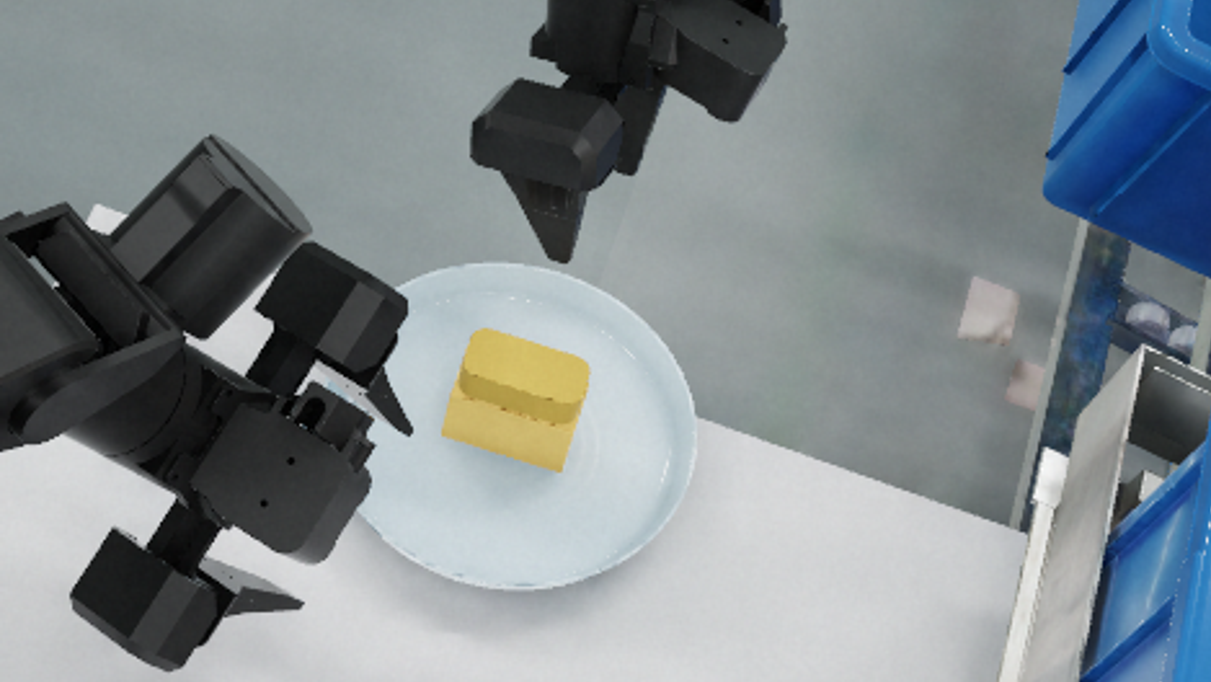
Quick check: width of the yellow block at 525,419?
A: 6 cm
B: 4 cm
A: 6 cm
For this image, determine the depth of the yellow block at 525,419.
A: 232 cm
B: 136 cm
B: 136 cm
